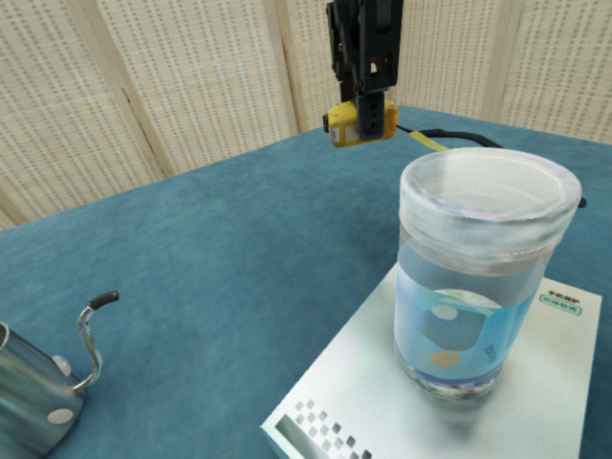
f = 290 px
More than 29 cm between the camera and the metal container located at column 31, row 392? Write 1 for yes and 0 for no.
0
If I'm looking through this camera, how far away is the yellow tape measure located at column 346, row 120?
25 cm
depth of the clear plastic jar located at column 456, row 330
12 cm
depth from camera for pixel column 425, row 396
15 cm
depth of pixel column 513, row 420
14 cm
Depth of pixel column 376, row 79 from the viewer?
21 cm
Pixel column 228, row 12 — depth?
81 cm
